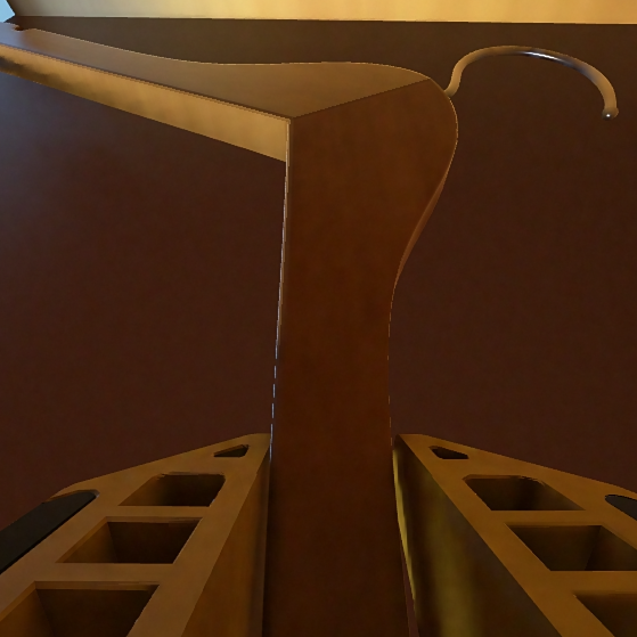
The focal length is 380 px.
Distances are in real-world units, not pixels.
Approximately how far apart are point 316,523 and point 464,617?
0.023m

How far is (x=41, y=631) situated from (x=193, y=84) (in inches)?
5.51

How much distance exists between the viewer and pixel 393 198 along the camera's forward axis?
9.3 centimetres

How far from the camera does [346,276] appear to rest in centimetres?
8.2

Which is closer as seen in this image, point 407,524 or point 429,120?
point 407,524

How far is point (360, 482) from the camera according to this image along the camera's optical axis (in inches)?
2.49

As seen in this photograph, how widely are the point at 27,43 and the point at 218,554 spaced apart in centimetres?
22.6

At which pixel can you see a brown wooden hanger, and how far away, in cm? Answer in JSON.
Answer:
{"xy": [386, 132], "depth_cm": 10.5}

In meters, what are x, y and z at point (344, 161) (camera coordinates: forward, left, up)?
(0.099, -0.007, 0.041)

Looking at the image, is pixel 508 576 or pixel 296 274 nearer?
pixel 508 576

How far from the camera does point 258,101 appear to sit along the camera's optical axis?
0.373 ft

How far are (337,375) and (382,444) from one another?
1.4 cm

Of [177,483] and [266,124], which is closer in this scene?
[177,483]

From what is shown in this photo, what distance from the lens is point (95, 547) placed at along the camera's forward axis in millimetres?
43

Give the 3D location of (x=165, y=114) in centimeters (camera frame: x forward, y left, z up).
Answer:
(13.5, 5.4, 7.3)

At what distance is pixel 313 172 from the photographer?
0.096m

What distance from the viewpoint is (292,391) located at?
7.0 cm

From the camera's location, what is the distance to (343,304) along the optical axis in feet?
0.258
